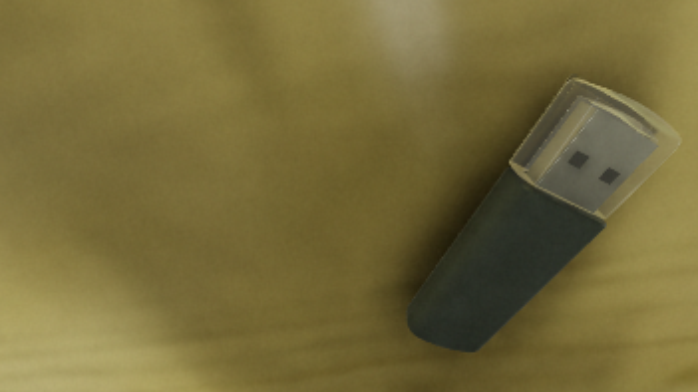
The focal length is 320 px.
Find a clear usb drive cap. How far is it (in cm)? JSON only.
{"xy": [601, 160], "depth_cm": 4.5}
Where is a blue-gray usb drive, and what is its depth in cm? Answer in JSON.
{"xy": [450, 315], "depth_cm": 6.2}
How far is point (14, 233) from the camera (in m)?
0.06
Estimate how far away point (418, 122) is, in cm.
5.0
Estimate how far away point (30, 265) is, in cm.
6.7
